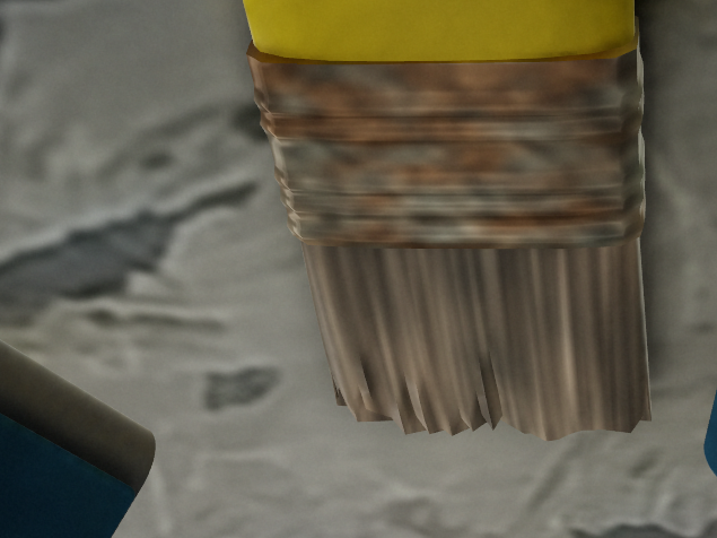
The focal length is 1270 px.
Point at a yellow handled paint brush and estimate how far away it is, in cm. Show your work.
Position in the image: (516, 94)
Opposite edges: (279, 183), (644, 175)
Apparent size = √((644 − 279)² + (183 − 175)²) = 365 px
Real size ≈ 5.2 cm
Distance = focal length × real size ÷ apparent size = 1270 × 5.2 ÷ 365 = 18.1 cm
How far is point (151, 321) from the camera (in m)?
0.22
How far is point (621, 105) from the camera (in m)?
0.17
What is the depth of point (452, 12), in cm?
15.8
